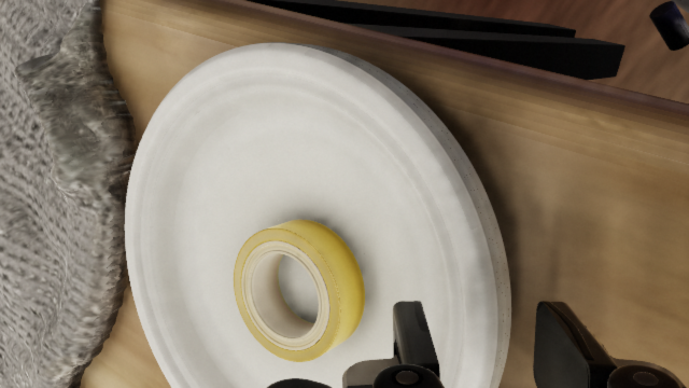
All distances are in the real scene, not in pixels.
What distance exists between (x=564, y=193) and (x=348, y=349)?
88 mm

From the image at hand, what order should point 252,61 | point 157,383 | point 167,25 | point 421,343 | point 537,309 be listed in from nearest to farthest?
1. point 421,343
2. point 537,309
3. point 252,61
4. point 167,25
5. point 157,383

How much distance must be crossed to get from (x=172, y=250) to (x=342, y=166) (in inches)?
3.43

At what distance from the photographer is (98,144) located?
0.891 feet

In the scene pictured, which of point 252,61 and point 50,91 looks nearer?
point 252,61

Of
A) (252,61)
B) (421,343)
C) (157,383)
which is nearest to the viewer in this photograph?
(421,343)

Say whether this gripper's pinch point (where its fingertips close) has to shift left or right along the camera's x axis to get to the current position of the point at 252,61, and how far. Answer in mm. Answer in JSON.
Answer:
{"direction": "left", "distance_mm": 62}

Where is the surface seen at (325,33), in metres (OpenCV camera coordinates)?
(-0.007, -0.055, 0.230)

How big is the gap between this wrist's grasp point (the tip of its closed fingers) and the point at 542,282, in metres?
0.038

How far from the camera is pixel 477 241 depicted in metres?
0.174

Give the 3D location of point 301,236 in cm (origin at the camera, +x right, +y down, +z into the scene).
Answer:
(-1.3, 1.3, 20.6)

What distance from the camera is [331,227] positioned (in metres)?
0.217

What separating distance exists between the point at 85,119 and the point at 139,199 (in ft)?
0.149

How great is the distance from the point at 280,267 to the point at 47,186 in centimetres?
13.4

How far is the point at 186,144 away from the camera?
239 millimetres

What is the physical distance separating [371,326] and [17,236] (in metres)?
0.195

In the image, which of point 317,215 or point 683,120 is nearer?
point 683,120

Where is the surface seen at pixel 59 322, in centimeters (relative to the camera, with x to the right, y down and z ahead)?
(-13.0, 5.9, 30.2)

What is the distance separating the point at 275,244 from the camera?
8.37 inches

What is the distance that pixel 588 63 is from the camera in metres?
0.848

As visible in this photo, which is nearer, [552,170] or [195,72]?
[552,170]

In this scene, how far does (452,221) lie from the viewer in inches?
6.90

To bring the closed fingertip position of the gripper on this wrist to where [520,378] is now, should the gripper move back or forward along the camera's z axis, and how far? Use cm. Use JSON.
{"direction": "forward", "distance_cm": 3.7}

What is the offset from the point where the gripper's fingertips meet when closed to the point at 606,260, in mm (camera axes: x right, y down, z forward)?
(38, -18, 16)

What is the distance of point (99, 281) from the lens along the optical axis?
0.291 meters

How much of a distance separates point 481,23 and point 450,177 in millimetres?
596

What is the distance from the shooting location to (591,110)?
0.181 meters
